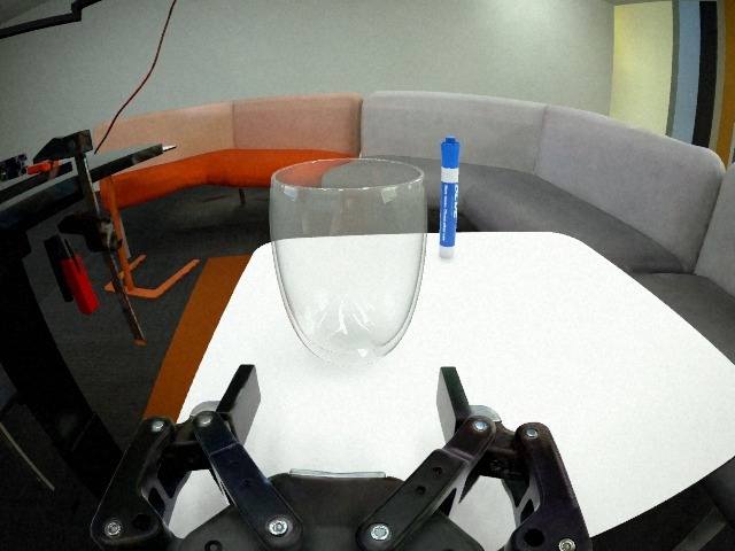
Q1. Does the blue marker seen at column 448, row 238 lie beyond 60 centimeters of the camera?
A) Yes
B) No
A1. B) No

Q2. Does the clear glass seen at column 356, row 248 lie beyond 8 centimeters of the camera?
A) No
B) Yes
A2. B) Yes

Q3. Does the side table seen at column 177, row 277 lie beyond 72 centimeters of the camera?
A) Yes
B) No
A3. A) Yes

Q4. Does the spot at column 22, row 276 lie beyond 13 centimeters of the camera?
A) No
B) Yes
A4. B) Yes

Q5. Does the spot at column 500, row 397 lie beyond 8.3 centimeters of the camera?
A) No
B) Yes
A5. B) Yes

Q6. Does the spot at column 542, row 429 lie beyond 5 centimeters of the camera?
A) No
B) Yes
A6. B) Yes

